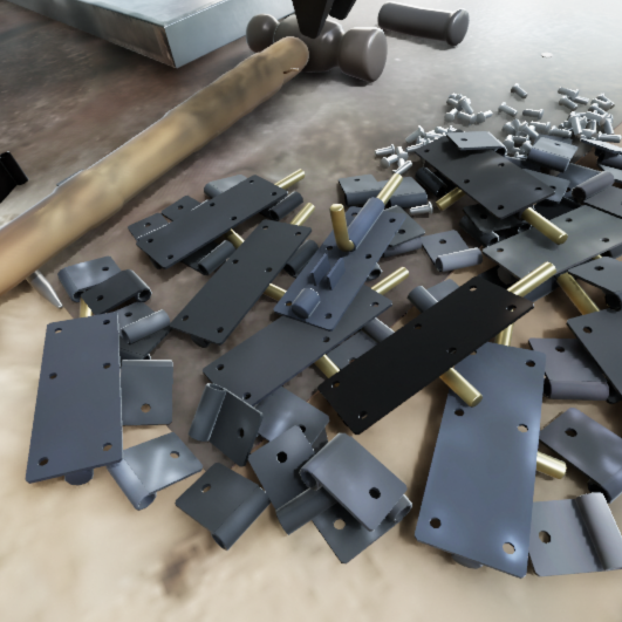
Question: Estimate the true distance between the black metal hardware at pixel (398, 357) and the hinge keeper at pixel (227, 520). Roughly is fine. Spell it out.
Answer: Eight centimetres

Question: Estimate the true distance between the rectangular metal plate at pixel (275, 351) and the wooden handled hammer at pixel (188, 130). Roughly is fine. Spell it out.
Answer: Fifteen centimetres

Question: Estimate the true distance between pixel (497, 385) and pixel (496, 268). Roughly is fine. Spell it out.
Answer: Seven centimetres

